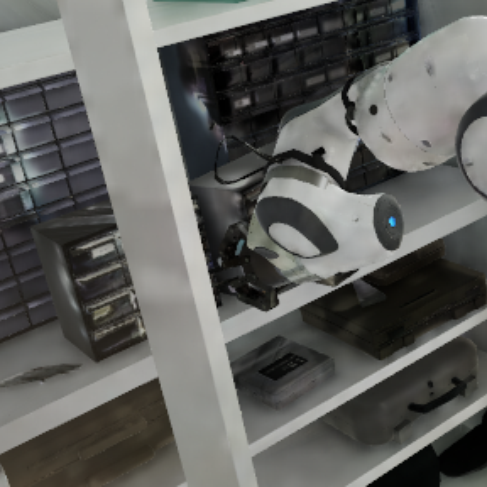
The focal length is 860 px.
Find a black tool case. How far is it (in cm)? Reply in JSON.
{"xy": [433, 298], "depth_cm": 170.9}
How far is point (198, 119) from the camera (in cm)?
158.6
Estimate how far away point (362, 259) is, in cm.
103.8
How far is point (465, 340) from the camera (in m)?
1.870
